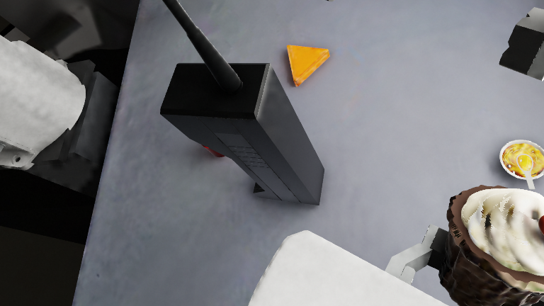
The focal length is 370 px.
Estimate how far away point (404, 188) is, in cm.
38.0
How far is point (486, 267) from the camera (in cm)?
16.8
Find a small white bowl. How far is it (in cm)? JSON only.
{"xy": [523, 164], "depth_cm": 34.5}
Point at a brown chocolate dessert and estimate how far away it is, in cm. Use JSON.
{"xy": [487, 278], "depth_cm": 17.4}
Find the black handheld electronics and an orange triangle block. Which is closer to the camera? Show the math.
Black handheld electronics: at (264, 121), depth ≈ 23.5 cm
Orange triangle block: at (300, 61), depth ≈ 47.3 cm
Comparison: 23.5 < 47.3
Closer to the camera: black handheld electronics
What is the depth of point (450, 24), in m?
0.454
